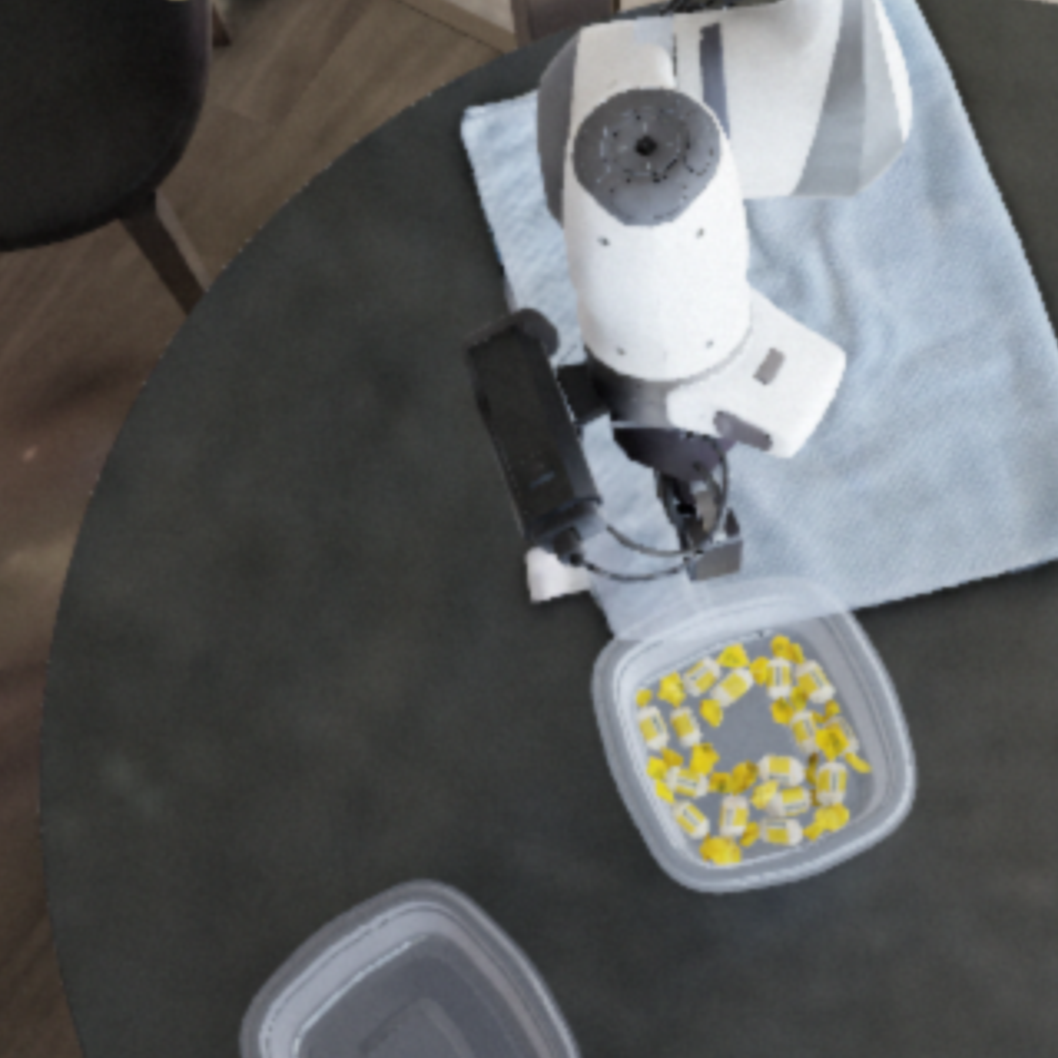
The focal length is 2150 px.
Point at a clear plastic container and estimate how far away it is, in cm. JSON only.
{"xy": [681, 641], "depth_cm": 134.9}
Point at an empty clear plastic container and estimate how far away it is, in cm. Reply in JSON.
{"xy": [422, 993], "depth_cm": 132.1}
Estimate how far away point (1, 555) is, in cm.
229.0
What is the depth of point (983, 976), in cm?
127.4
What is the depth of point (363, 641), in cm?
141.3
